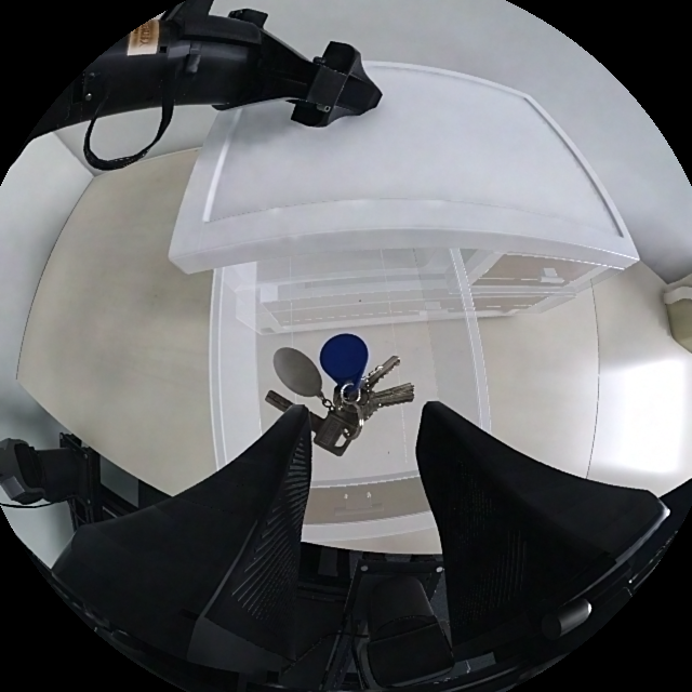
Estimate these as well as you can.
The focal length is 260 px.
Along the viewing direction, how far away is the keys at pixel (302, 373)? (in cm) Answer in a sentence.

The estimated depth of the keys at pixel (302, 373) from the camera is 17 centimeters.

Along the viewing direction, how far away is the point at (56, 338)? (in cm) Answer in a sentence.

The estimated depth of the point at (56, 338) from the camera is 34 centimeters.

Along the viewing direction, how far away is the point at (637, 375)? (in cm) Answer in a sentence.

The estimated depth of the point at (637, 375) from the camera is 33 centimeters.

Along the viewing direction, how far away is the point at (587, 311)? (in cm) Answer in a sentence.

The estimated depth of the point at (587, 311) from the camera is 35 centimeters.

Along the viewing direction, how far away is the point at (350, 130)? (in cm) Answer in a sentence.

The estimated depth of the point at (350, 130) from the camera is 13 centimeters.

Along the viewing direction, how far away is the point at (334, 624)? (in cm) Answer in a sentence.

The estimated depth of the point at (334, 624) from the camera is 25 centimeters.

